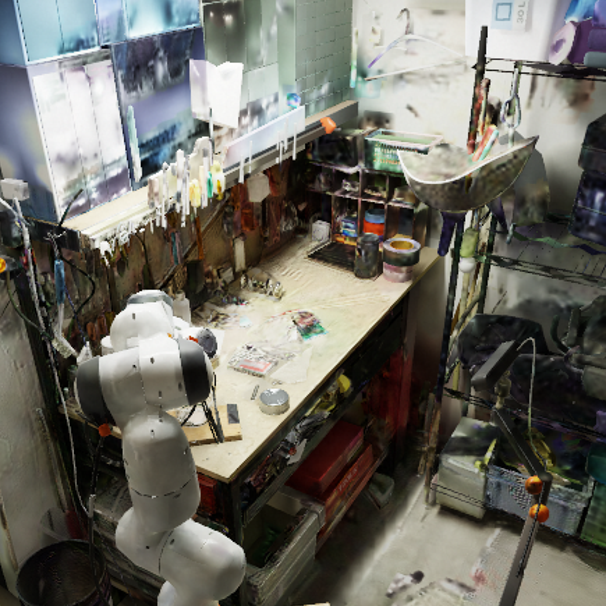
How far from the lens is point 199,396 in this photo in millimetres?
1078

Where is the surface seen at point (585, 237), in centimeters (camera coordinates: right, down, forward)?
(86.7, -19.7, 218.1)

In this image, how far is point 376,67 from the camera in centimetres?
270.3

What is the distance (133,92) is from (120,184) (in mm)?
223

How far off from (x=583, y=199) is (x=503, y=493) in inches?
44.69

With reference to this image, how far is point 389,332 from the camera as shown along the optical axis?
2.512 m

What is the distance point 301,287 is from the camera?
8.433ft

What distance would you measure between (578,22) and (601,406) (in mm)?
1151

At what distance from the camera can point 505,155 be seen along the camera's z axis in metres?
1.982

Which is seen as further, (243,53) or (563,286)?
(563,286)

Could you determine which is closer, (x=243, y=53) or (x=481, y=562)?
(x=243, y=53)

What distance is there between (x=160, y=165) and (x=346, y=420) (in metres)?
1.591

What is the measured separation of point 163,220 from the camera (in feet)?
5.734

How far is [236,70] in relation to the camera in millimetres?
1971

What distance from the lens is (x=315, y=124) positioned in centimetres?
239.8

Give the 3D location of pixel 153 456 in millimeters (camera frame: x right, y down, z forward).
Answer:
(-223, 229, 1011)

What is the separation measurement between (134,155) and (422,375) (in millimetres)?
1905

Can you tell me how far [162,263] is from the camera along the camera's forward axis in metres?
2.230

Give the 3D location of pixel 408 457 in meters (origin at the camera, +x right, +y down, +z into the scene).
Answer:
(0.478, 0.705, 3.112)

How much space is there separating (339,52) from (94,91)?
1.196m
